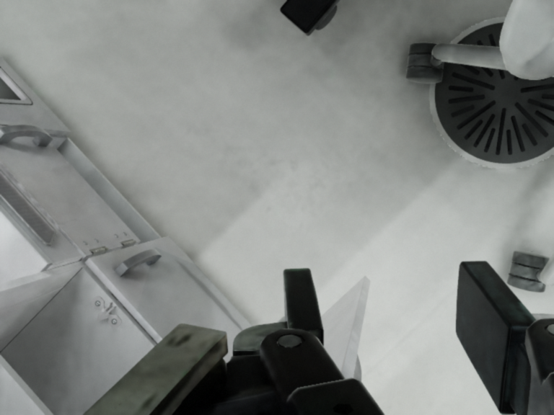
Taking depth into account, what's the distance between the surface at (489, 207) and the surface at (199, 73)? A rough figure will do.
Approximately 22 inches.

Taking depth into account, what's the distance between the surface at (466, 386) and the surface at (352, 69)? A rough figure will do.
Approximately 23 inches.

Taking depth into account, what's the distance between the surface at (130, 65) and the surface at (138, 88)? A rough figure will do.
Approximately 2 inches.

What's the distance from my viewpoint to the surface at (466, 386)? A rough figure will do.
Approximately 43 inches.

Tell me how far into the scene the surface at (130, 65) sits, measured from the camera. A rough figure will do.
Approximately 46 inches.

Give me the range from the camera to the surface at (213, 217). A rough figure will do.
Approximately 46 inches.

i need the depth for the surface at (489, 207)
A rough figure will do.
Approximately 42 inches.

